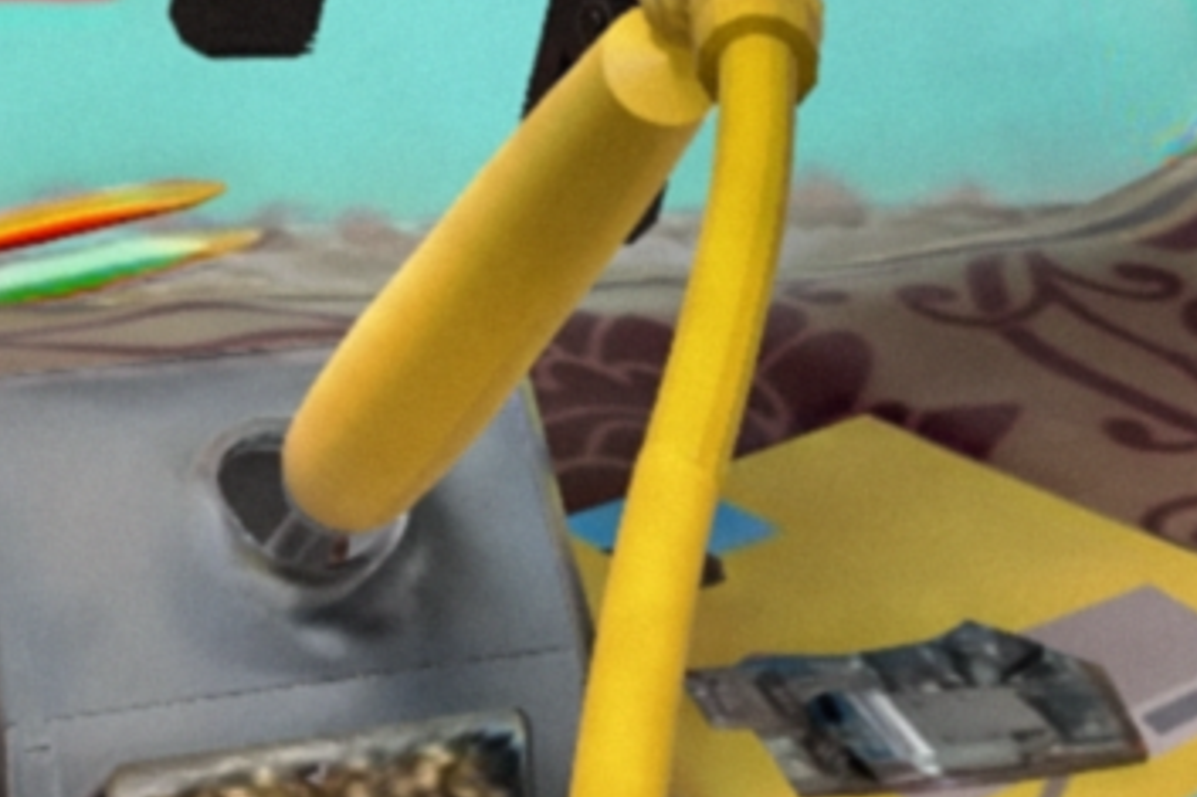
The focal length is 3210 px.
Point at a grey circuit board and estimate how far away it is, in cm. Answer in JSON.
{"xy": [927, 696], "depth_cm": 46.1}
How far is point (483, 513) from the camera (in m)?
0.39
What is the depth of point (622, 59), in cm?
24.0
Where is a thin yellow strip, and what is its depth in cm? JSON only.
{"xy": [89, 211], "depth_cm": 61.8}
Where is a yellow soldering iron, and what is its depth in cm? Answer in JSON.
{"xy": [422, 418], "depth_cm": 30.1}
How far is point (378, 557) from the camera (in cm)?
36.9
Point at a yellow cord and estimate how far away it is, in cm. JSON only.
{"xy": [761, 55], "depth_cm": 19.6}
